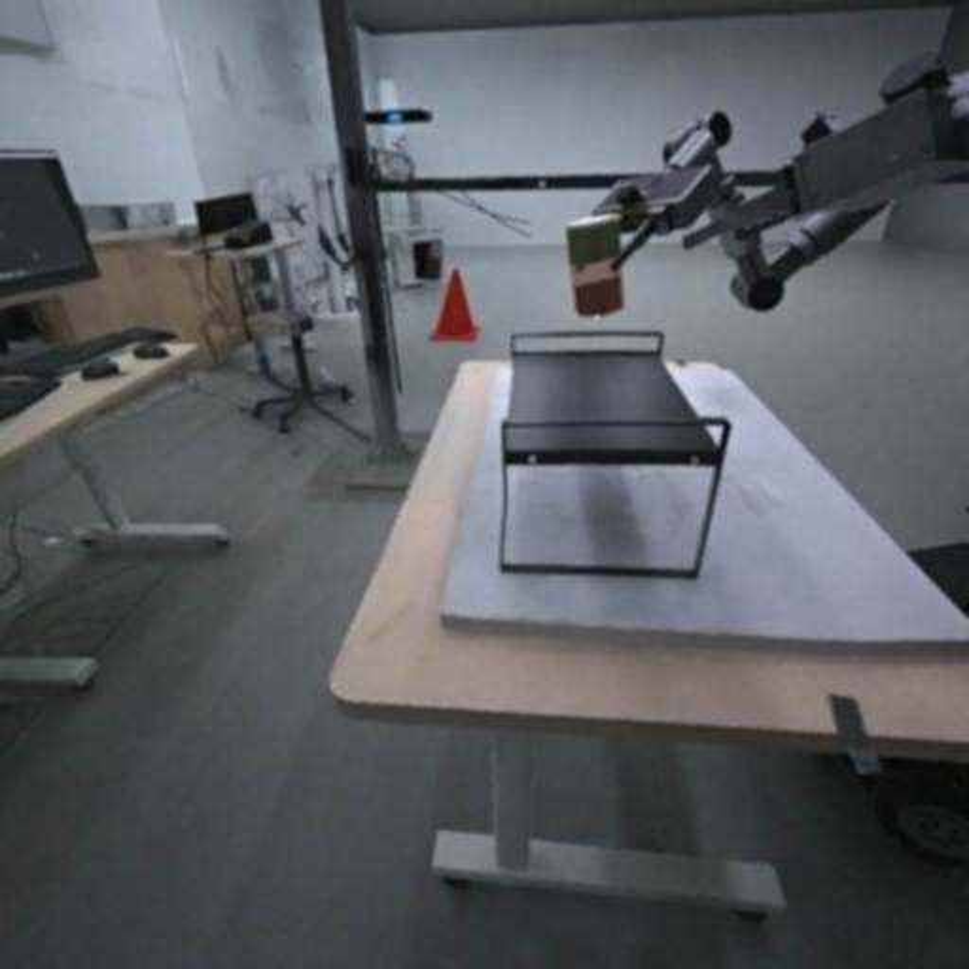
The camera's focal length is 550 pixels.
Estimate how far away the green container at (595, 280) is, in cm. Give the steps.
Physical size ≈ 12.8 cm
Endpoints: (592, 218), (598, 317)
Apparent size = √((598 − 592)² + (317 − 218)²) = 99 px
Depth = focal length × physical size / apparent size = 550 × 12.8 / 99 = 71.1 cm
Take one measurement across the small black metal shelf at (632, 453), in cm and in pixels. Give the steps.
Physical size ≈ 20.8 cm
Endpoints: (501, 449), (724, 457)
Apparent size = √((724 − 501)² + (457 − 449)²) = 223 px
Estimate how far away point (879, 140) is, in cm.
35.3
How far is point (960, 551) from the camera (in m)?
1.147
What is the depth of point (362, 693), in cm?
48.8
